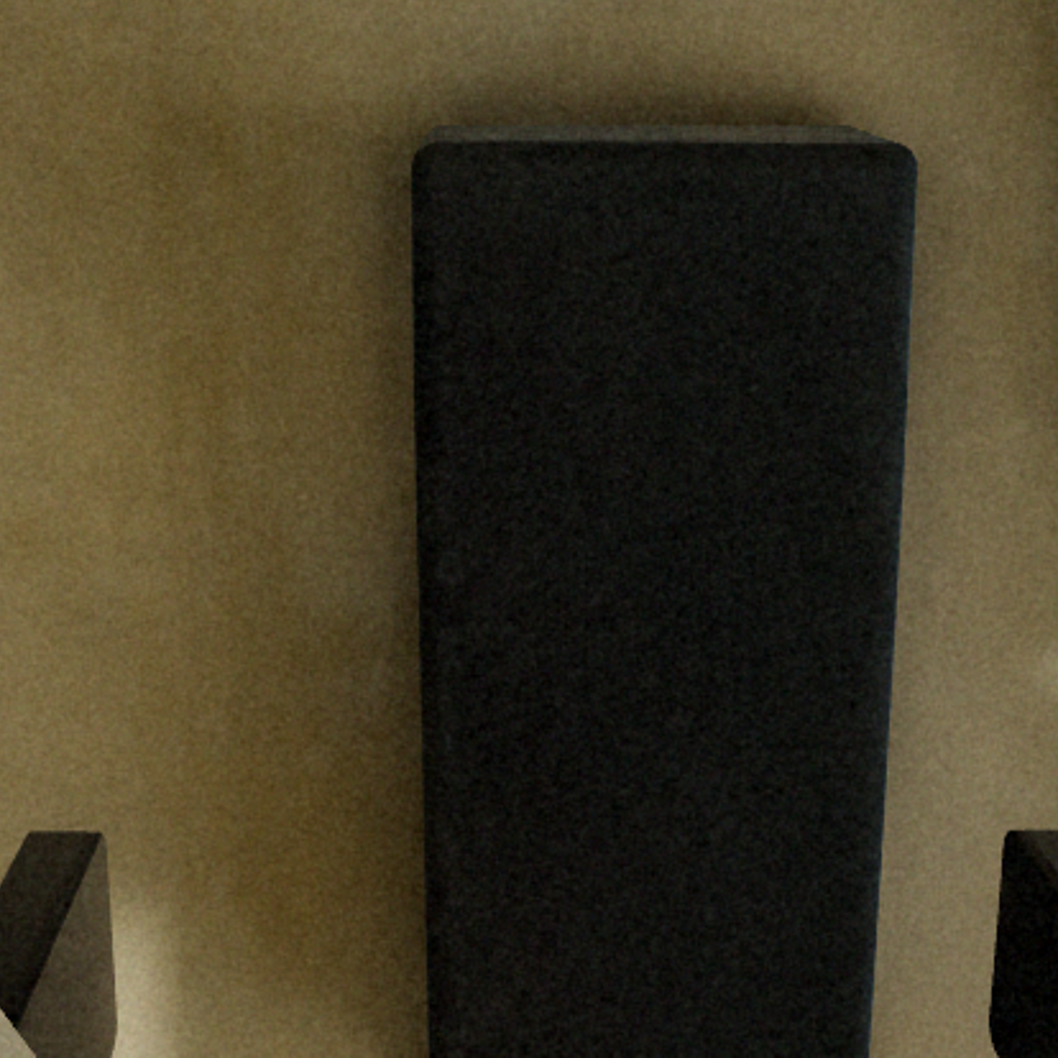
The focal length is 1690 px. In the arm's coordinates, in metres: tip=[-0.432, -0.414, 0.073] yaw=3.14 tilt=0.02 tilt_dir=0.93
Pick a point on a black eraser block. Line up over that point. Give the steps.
Black eraser block: at (698, 371)
Going straight down, the gripper lands at: (544, 804)
Offset right in the image ≈ 0.015 m
Offset up in the image ≈ 0.047 m
Image right, in the arm's axes = (cos(yaw), sin(yaw)) = (cos(3.14), sin(3.14)) = (-1.000, 0.002)
Image up, in the arm's axes = (-sin(yaw), cos(yaw)) = (-0.002, -1.000)
Move = offset right × image right + offset up × image up = 0.015 × (-1.000, 0.002) + 0.047 × (-0.002, -1.000) = (-0.015, -0.047) m
Goal = tip + move = (-0.432, -0.414) + (-0.015, -0.047) = (-0.447, -0.461) m
Distance to move = √((-0.015)² + (-0.047)²) = 0.049 m
Already lined up (within 0.02 m)? 0.049 ≥ 0.02, so no
